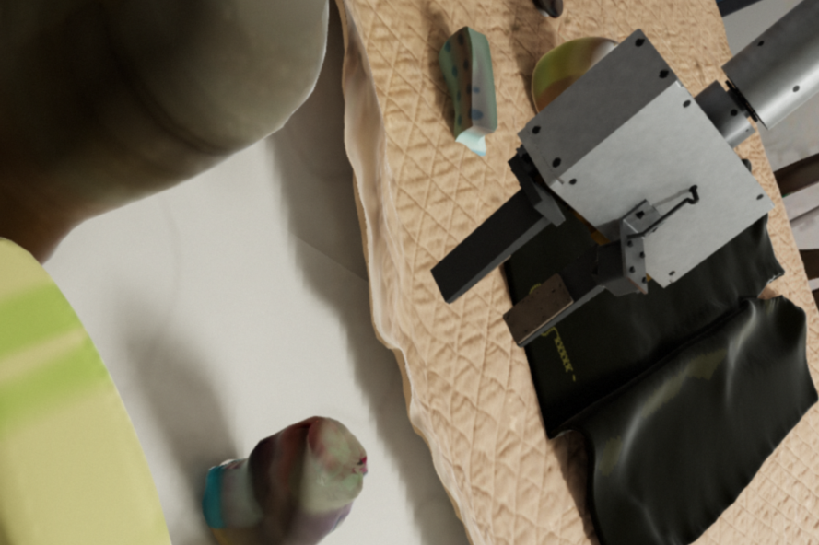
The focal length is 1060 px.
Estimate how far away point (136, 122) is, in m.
0.39
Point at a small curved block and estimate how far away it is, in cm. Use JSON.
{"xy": [460, 49], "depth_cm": 82.5}
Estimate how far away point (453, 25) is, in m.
0.86
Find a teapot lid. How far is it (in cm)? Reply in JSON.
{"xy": [543, 1], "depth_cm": 97.9}
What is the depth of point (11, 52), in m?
0.40
